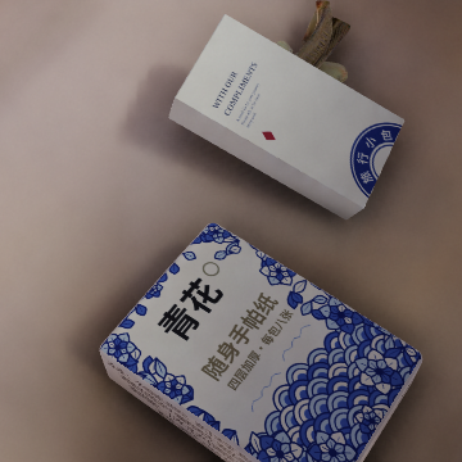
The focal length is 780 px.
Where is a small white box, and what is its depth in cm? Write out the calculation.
Pixel: (293, 103)
Edge pixels: (194, 64), (379, 173)
Size in the image = sqrt((379 - 194)^2 + (173 - 64)^2) = 215 px
Actual size: about 5.6 cm
Distance from the camera = focal length * actual size / size in the image = 780 * 5.6 / 215 = 20.3 cm
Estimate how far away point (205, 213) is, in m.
0.21
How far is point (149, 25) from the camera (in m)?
0.25
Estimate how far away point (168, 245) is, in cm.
20.8
